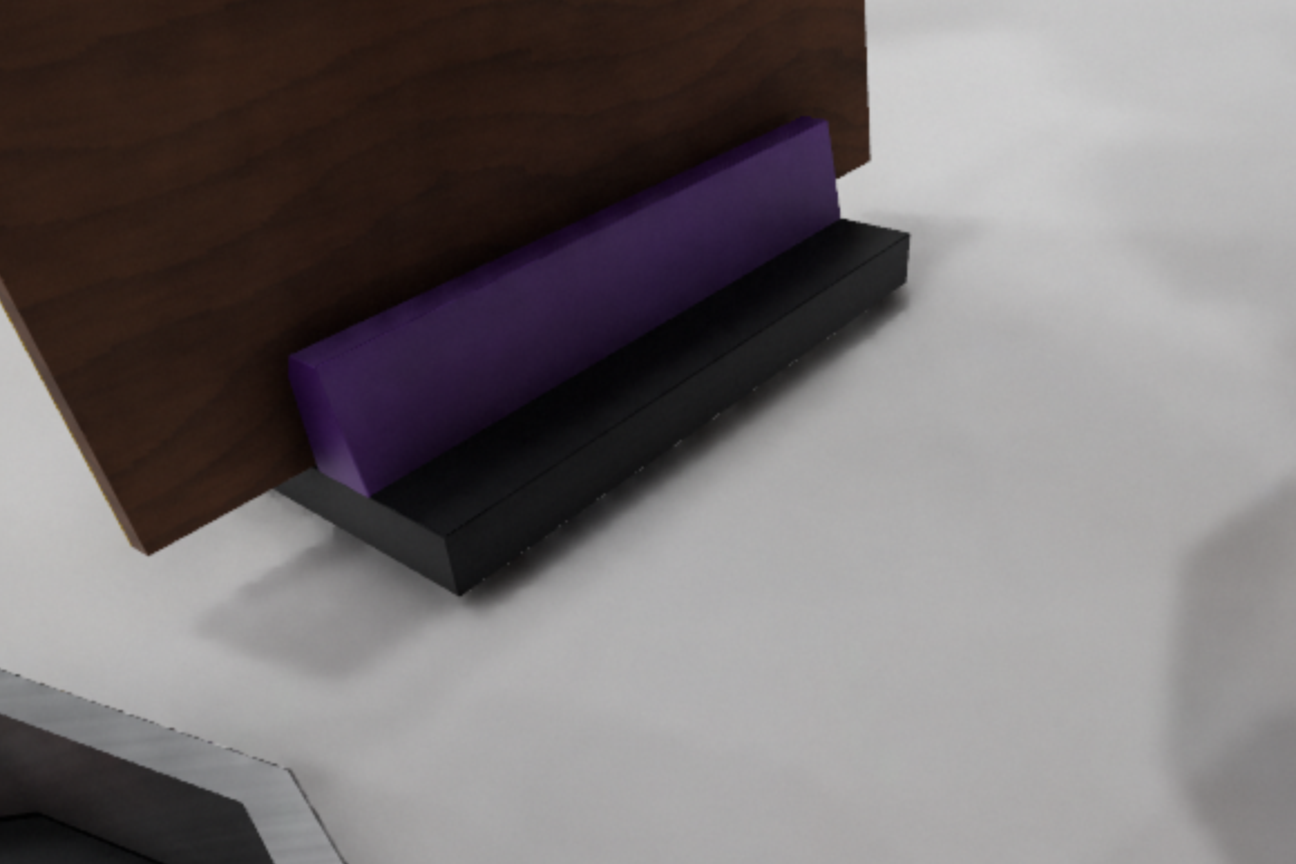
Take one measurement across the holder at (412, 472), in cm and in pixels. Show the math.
Actual size ~ 2.7 cm
Opposite edges: (514, 250), (659, 456)
Apparent size = sqrt((659 - 514)**2 + (456 - 250)**2) = 252 px
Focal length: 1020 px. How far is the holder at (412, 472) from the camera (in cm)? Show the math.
Distance from the camera = focal length * actual size / apparent size = 1020 * 2.7 / 252 = 10.9 cm
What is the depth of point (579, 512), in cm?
10.6
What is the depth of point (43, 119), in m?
0.077
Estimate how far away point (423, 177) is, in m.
0.103
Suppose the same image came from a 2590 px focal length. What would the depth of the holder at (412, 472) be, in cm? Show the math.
Distance from the camera = focal length * actual size / apparent size = 2590 * 2.7 / 252 = 27.8 cm
